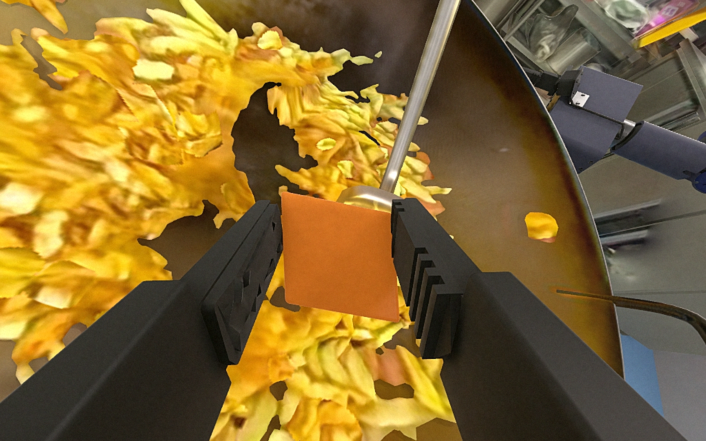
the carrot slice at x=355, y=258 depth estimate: 6.8 cm
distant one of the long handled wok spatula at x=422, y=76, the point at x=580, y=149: The point at x=580, y=149
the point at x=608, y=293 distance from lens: 18.6 cm
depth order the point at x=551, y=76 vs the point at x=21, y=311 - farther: The point at x=551, y=76
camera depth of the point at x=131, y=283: 19.5 cm
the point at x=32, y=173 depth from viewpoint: 17.9 cm
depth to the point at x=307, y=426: 17.2 cm
